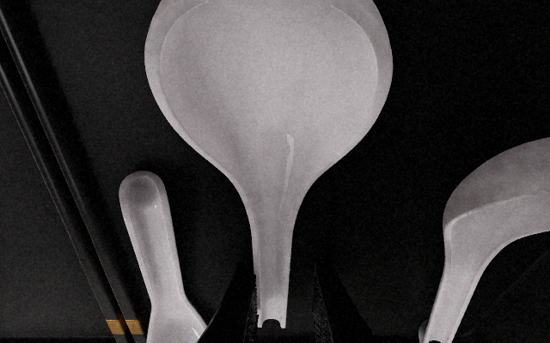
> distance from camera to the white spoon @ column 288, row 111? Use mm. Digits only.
88
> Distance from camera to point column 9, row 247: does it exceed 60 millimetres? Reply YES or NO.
YES
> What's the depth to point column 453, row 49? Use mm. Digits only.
80
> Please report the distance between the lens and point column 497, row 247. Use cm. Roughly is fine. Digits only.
12
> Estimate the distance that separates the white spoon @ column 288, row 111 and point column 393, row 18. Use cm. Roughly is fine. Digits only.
3
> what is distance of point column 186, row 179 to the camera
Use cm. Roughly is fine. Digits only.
11
